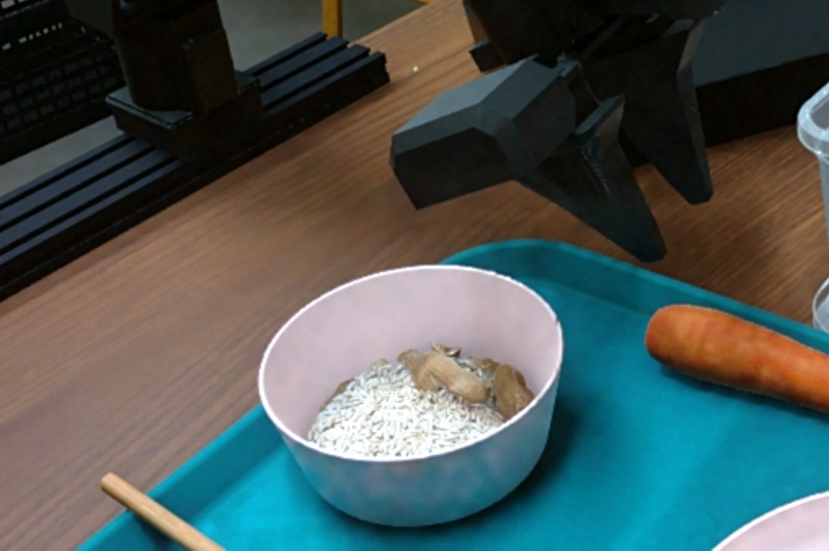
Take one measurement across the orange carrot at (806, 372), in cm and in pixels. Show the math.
Real size ≈ 2.3 cm
Edges: (796, 403), (814, 349)
Size in the image = √((814 - 796)² + (403 - 349)²) = 57 px
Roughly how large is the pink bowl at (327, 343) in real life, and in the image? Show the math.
Real size ≈ 11.6 cm
Edges: (294, 456), (559, 324)
Size in the image = √((559 - 294)² + (456 - 324)²) = 296 px
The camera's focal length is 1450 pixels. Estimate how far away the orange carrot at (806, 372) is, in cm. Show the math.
Distance from the camera = focal length × real size / size in the image = 1450 × 2.3 / 57 = 58.5 cm
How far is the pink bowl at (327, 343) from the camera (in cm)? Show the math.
Distance from the camera = focal length × real size / size in the image = 1450 × 11.6 / 296 = 56.8 cm
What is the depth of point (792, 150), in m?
0.765
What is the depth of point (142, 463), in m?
0.609
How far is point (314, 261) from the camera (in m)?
0.726
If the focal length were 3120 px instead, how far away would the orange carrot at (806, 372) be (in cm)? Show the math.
Distance from the camera = focal length × real size / size in the image = 3120 × 2.3 / 57 = 125.9 cm
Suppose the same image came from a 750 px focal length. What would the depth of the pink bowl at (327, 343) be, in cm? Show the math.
Distance from the camera = focal length × real size / size in the image = 750 × 11.6 / 296 = 29.4 cm
